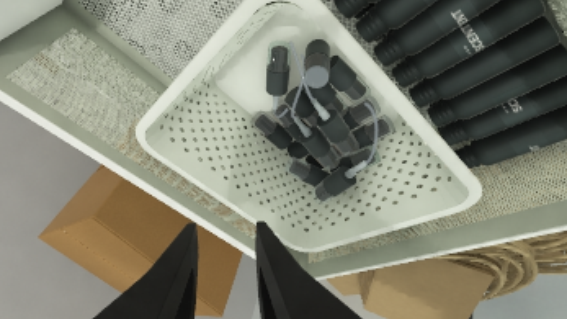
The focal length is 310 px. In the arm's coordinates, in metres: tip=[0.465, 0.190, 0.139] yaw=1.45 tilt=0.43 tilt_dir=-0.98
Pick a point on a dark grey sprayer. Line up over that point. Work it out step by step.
Dark grey sprayer: pixel (308, 138)
Where the gripper would land: (307, 25)
Gap right in the picture ≈ 0.020 m
Gap up in the picture ≈ -0.086 m
Picture right, in the arm's axes = (cos(yaw), sin(yaw)) = (cos(1.45), sin(1.45)) = (0.121, 0.993)
Picture up, in the arm's axes = (-sin(yaw), cos(yaw)) = (-0.993, 0.121)
Move = gap right * picture right + gap up * picture up = 0.020 * (0.121, 0.993) + (-0.086) * (-0.993, 0.121) = (0.088, 0.009) m
Goal = tip + move = (0.465, 0.190) + (0.088, 0.009) = (0.553, 0.199) m
Length of the move = sqrt(0.088^2 + 0.009^2) = 0.088 m
Lined up to begin with (within 0.02 m)? 0.088 >= 0.02, so no
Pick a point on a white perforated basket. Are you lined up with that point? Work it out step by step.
White perforated basket: pixel (280, 13)
Where the gripper would land: (307, 25)
Gap right in the picture ≈ -0.021 m
Gap up in the picture ≈ 0.007 m
Picture right, in the arm's axes = (cos(yaw), sin(yaw)) = (cos(1.45), sin(1.45)) = (0.121, 0.993)
Picture up, in the arm's axes = (-sin(yaw), cos(yaw)) = (-0.993, 0.121)
Move = gap right * picture right + gap up * picture up = -0.021 * (0.121, 0.993) + 0.007 * (-0.993, 0.121) = (-0.009, -0.020) m
Goal = tip + move = (0.465, 0.190) + (-0.009, -0.020) = (0.456, 0.170) m
Length of the move = sqrt((-0.009)^2 + (-0.020)^2) = 0.022 m
Lined up (within 0.02 m)? 0.022 >= 0.02, so no
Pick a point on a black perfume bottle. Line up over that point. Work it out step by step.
Black perfume bottle: pixel (538, 136)
Where the gripper would land: (307, 25)
Gap right in the picture ≈ 0.171 m
Gap up in the picture ≈ -0.043 m
Picture right, in the arm's axes = (cos(yaw), sin(yaw)) = (cos(1.45), sin(1.45)) = (0.121, 0.993)
Picture up, in the arm's axes = (-sin(yaw), cos(yaw)) = (-0.993, 0.121)
Move = gap right * picture right + gap up * picture up = 0.171 * (0.121, 0.993) + (-0.043) * (-0.993, 0.121) = (0.063, 0.165) m
Goal = tip + move = (0.465, 0.190) + (0.063, 0.165) = (0.528, 0.355) m
Length of the move = sqrt(0.063^2 + 0.165^2) = 0.177 m
Lined up to begin with (within 0.02 m)? 0.177 >= 0.02, so no
